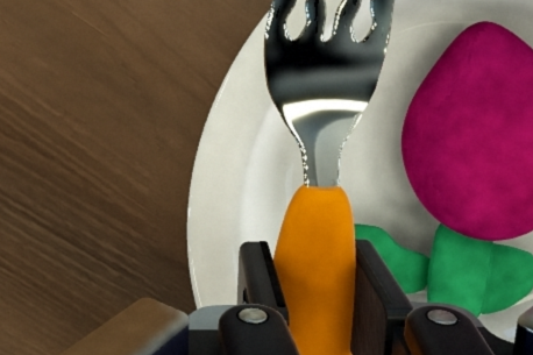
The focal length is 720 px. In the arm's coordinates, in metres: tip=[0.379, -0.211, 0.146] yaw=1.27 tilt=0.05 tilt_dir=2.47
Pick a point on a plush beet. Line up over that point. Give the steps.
Plush beet: pixel (498, 111)
Where the gripper would land: (259, 186)
Error right in the picture ~ 0.077 m
Error up in the picture ~ 0.030 m
Picture right, in the arm's axes = (cos(yaw), sin(yaw)) = (cos(1.27), sin(1.27)) = (0.296, 0.955)
Picture up, in the arm's axes = (-sin(yaw), cos(yaw)) = (-0.955, 0.296)
Move = error right * picture right + error up * picture up = 0.077 * (0.296, 0.955) + 0.030 * (-0.955, 0.296) = (-0.006, 0.082) m
New position = tip + move = (0.379, -0.211) + (-0.006, 0.082) = (0.373, -0.129) m
Length of the move = sqrt((-0.006)**2 + 0.082**2) = 0.082 m
Already lined up (within 0.02 m)? 0.082 >= 0.02, so no
